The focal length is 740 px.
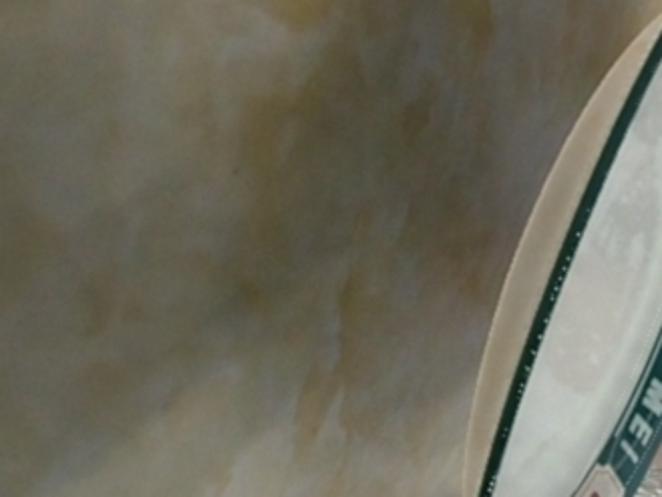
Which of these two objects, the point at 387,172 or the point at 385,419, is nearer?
the point at 387,172

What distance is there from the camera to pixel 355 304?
177 millimetres

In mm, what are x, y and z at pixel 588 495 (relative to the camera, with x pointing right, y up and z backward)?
(83, -82, -223)

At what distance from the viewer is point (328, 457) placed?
0.19 metres

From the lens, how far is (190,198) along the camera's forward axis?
0.408ft

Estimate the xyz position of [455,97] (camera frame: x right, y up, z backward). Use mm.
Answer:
(30, 37, -178)

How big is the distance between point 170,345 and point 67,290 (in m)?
0.03

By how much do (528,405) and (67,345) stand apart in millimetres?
101

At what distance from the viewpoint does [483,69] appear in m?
0.18

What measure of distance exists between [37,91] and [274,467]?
0.11 metres

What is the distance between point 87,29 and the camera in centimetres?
9.7

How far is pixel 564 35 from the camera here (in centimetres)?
21.2

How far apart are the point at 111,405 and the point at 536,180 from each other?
0.529 feet

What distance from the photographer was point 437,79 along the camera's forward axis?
0.554ft

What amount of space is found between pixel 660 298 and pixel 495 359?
0.495 ft

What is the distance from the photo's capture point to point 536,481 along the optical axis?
19.1 centimetres

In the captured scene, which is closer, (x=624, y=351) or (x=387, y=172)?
(x=387, y=172)

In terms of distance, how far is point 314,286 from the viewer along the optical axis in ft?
0.53

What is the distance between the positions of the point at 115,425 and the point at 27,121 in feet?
0.19

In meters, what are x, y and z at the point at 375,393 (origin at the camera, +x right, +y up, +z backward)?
(0.012, -0.040, -0.202)
